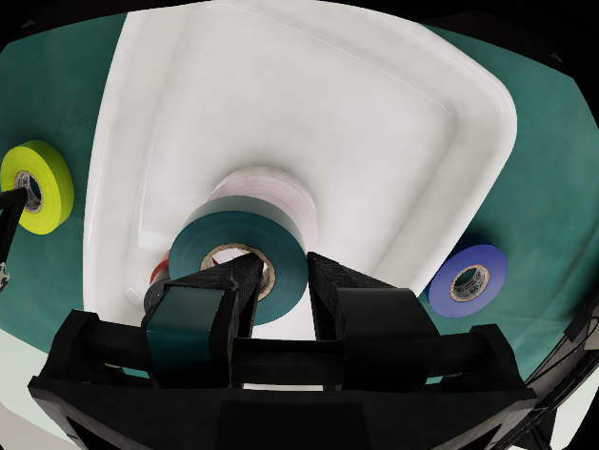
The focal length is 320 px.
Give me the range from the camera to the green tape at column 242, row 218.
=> 0.137 m.
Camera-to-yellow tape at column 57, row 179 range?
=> 0.185 m.
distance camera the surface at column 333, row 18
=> 0.138 m.
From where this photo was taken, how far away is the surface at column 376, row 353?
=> 0.077 m.
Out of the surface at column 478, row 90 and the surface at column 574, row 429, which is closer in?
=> The surface at column 478, row 90.
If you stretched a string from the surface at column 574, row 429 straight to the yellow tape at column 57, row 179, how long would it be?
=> 1.806 m.
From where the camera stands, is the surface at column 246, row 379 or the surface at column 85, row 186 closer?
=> The surface at column 246, row 379.
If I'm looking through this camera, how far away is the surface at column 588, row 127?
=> 0.182 m.
